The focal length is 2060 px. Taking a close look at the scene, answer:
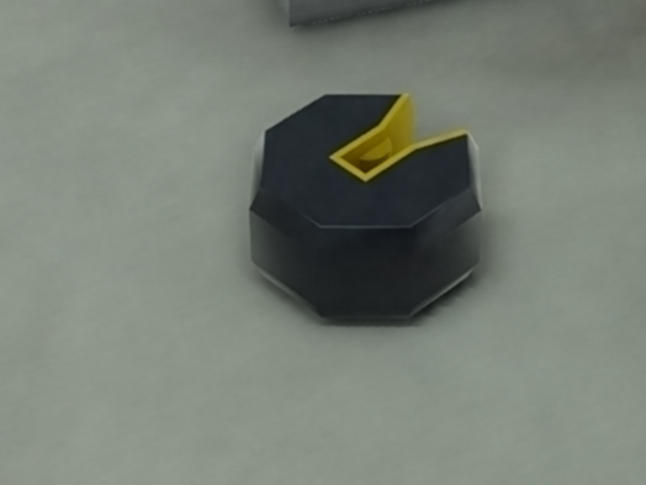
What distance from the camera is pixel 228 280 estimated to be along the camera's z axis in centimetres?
30.6

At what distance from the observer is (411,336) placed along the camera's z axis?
0.297 metres

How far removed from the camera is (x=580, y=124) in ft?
1.091

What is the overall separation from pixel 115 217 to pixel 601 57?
3.47 inches

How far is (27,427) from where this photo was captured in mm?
285

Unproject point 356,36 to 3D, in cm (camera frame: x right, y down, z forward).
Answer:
(0.6, -3.5, 35.0)

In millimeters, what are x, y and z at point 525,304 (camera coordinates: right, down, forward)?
(30, 9, 302)

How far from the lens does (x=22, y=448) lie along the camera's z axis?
283 mm

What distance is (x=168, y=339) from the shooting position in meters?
0.297

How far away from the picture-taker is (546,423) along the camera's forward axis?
285 mm

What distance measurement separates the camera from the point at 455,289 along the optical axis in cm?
30.4

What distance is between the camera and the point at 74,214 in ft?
1.042

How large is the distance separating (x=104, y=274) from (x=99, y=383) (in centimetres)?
2.2

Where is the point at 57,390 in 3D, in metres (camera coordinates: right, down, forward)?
(-0.037, 0.021, 0.290)
